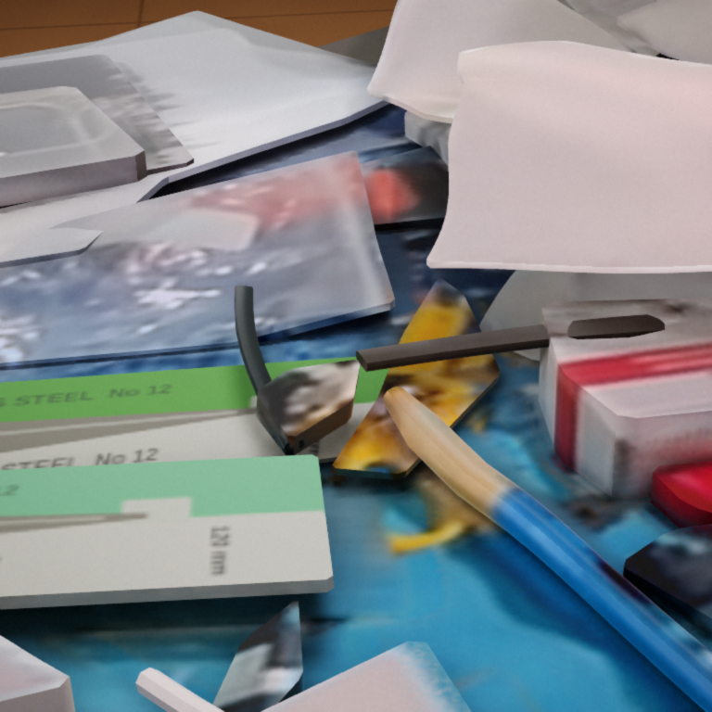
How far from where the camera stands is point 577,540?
0.325 m

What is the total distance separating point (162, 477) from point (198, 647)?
0.037 m

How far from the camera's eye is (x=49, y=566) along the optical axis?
12.43 inches

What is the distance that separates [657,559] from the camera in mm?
326

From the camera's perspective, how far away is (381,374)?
38.4 centimetres

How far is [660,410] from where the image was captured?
1.113 ft

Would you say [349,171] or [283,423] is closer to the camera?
[283,423]

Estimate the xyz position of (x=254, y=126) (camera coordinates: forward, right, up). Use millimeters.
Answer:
(486, -28, 64)

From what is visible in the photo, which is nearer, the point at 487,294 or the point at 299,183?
the point at 487,294

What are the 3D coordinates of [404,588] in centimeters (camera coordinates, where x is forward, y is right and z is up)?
(32.9, 0.9, -4.4)

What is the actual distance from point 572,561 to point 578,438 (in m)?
0.037

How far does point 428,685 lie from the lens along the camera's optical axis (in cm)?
28.5

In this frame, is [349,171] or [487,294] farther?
[349,171]

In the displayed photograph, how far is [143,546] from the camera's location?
0.319 m

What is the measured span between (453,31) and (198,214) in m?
0.093

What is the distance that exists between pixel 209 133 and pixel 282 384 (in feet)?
0.481

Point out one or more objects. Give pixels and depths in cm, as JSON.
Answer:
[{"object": "white cable", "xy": [169, 695], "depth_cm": 28.4}, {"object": "long blue rod", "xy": [608, 584], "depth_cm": 31.5}, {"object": "small plastic bag", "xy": [297, 253], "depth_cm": 42.3}]

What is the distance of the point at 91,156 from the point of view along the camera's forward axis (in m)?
0.452
